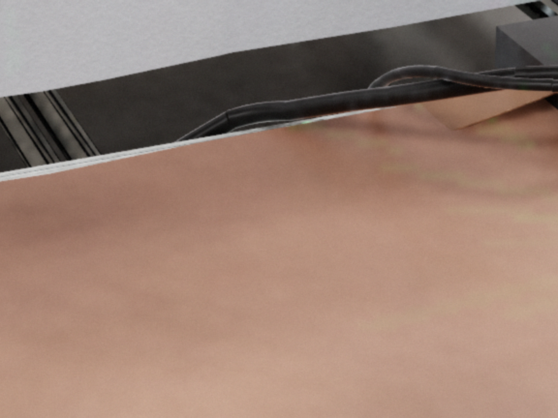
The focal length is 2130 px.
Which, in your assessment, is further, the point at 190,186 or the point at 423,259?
the point at 190,186

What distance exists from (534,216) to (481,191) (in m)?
0.037

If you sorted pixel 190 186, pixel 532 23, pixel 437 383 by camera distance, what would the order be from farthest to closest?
pixel 532 23, pixel 190 186, pixel 437 383

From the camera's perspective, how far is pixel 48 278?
103.0cm

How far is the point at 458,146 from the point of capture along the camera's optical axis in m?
1.149

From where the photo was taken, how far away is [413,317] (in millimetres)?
992

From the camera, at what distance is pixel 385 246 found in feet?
3.453

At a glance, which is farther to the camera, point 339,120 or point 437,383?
point 339,120

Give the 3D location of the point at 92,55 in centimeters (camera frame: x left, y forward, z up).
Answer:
(16.1, 183.3, 13.2)

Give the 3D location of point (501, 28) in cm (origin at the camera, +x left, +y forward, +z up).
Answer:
(-12.9, 123.9, 10.5)

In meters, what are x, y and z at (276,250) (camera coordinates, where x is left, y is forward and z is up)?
(0.001, 1.051, -0.020)

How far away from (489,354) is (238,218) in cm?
17.7

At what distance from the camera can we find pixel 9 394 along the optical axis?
94.0cm

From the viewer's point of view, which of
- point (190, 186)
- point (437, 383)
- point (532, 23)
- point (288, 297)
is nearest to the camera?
point (437, 383)

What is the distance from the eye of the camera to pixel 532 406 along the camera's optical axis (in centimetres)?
92.4

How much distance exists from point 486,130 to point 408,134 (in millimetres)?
43

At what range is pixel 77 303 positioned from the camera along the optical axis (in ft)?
3.309

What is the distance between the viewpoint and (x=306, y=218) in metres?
1.080

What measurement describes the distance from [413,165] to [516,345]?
7.31 inches

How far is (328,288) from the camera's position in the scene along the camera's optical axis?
101.7 cm

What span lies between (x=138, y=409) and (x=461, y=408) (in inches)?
5.54

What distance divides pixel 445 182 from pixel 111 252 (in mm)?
183

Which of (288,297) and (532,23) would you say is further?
(532,23)
